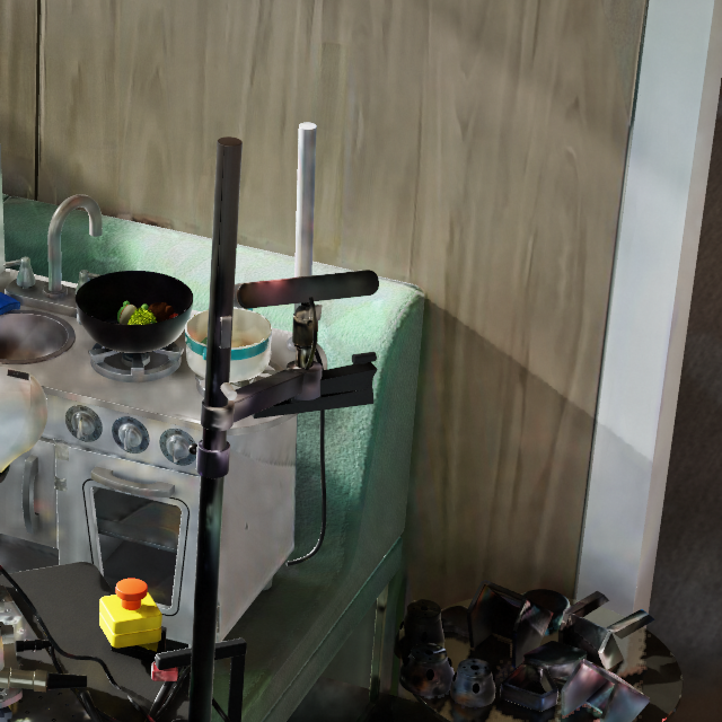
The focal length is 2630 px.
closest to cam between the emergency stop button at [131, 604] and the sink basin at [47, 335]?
The emergency stop button is closer.

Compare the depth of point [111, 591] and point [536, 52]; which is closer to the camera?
Looks like point [111, 591].

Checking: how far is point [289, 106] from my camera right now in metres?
It's about 4.22 meters away.

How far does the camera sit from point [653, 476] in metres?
Roughly 4.28 meters.

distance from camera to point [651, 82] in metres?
The camera is 3.99 meters from point [651, 82].

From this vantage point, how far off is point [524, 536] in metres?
About 4.39 meters from the camera.

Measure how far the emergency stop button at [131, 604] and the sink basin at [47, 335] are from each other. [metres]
Straight line: 0.73 meters.

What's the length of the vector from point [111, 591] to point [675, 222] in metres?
They're about 1.12 meters apart.

